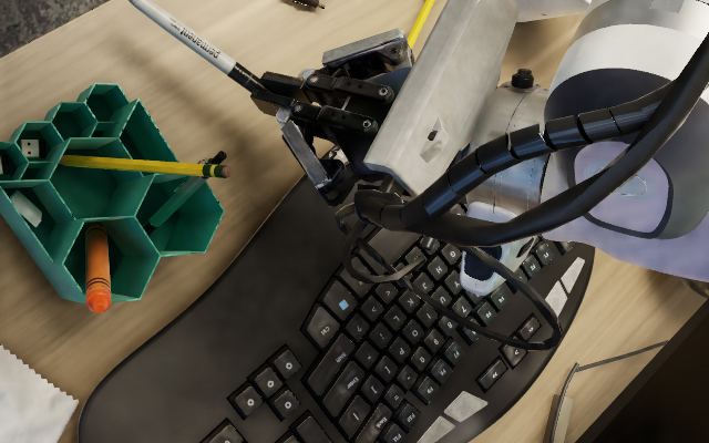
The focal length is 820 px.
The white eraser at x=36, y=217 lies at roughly twenty inches from the camera.
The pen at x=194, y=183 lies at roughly twenty-one inches from the camera.
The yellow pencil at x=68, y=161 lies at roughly twenty-two inches from the camera.
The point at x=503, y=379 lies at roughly twenty-seven inches from the camera.
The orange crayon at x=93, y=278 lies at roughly nineteen inches from the camera.
